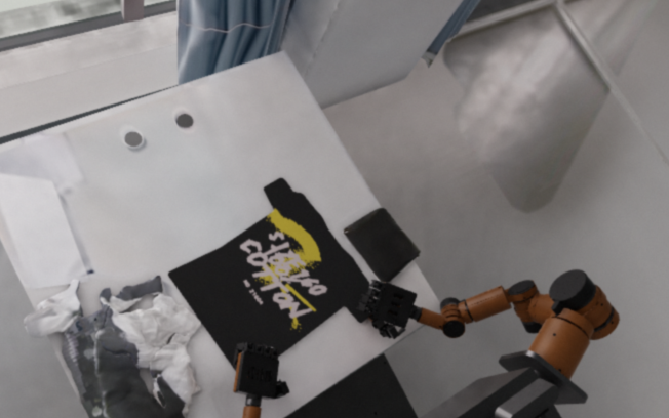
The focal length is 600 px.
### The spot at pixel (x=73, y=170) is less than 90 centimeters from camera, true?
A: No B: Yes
A: No

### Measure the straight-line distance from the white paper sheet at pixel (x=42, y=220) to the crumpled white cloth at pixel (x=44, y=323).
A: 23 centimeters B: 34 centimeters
B: 34 centimeters

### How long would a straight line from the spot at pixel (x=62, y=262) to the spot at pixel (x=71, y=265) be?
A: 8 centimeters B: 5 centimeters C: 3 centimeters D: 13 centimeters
C: 3 centimeters

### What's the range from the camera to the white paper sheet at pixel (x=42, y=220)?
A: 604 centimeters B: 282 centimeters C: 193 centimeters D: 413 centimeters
C: 193 centimeters

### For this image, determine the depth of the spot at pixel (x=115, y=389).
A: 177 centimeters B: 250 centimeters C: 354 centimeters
A: 177 centimeters

